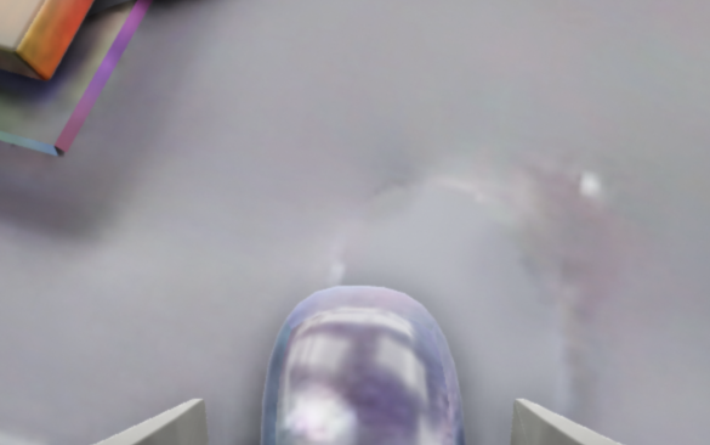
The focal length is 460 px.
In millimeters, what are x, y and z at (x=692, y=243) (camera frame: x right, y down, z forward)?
(107, 7, 143)

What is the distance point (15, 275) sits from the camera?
142 mm

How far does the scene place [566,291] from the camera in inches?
5.48

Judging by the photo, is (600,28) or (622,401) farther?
(600,28)

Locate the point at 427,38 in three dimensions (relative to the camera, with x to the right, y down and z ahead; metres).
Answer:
(0.027, -0.067, 0.167)

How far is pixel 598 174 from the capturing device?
15.1cm

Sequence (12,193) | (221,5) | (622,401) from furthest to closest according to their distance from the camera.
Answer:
(221,5) > (12,193) > (622,401)

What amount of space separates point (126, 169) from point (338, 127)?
71 millimetres

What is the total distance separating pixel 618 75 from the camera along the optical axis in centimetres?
16.2

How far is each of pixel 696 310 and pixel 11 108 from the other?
0.228 metres

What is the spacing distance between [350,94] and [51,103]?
0.100 m

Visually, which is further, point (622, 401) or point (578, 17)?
point (578, 17)

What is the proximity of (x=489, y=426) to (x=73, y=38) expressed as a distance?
186 mm

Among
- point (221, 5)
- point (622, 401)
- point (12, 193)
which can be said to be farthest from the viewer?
point (221, 5)

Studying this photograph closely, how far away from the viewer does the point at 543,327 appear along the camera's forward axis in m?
0.136

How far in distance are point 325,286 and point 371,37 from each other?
92mm

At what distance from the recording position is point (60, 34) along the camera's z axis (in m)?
0.152

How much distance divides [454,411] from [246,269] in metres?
0.073

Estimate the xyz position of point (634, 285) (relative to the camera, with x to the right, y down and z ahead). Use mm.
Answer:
(86, 19, 140)

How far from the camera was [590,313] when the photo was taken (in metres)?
0.137

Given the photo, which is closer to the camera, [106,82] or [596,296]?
[596,296]

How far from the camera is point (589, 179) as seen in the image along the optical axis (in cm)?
15.0

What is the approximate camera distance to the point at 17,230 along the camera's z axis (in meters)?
0.146
